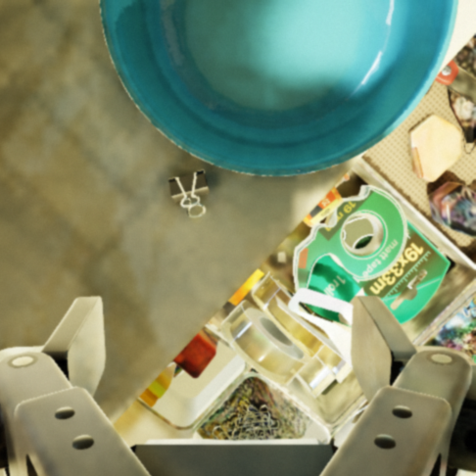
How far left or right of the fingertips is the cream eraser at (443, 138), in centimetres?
right 15.6
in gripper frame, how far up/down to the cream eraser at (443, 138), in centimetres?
up 2.3
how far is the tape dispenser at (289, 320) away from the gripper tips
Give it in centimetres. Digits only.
22.7
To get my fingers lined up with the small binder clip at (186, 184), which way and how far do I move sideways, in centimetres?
left 1.7
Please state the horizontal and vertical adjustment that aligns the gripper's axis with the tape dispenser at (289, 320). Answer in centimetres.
right 4.1; down 9.0
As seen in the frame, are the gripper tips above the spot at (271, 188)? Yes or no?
no
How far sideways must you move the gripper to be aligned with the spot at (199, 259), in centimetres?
left 1.2
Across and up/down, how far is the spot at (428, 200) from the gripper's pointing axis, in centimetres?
right 14.9; down 2.1
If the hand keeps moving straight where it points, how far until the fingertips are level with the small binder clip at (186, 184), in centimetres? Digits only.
7.7
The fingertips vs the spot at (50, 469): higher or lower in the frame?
higher
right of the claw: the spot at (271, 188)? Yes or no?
yes
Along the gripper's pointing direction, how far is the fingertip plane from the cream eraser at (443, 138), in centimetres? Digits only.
27.2
